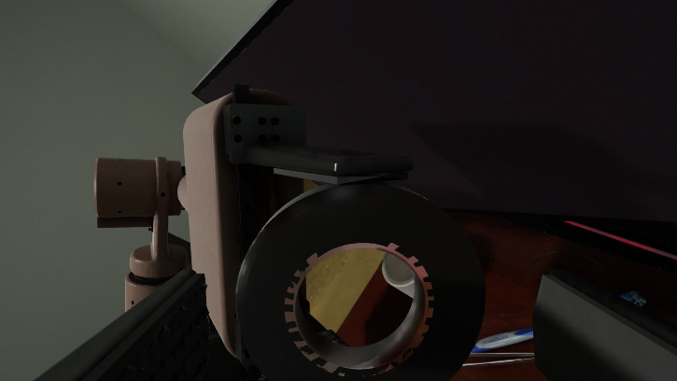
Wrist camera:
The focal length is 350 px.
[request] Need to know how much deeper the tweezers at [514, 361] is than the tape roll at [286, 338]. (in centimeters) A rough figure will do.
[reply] ~29 centimeters.
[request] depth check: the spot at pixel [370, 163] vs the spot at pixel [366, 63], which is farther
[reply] The spot at pixel [366, 63].
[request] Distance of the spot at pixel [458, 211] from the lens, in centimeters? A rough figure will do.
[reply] ~45 centimeters.
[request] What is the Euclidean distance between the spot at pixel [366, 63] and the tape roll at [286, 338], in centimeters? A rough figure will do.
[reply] ~23 centimeters.
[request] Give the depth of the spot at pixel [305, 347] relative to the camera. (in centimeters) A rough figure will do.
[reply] ~10 centimeters.
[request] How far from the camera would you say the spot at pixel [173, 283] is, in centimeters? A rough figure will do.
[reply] ~8 centimeters.
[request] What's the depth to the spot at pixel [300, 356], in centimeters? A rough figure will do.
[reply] ~10 centimeters.
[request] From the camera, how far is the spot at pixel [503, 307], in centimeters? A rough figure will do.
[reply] ~43 centimeters.
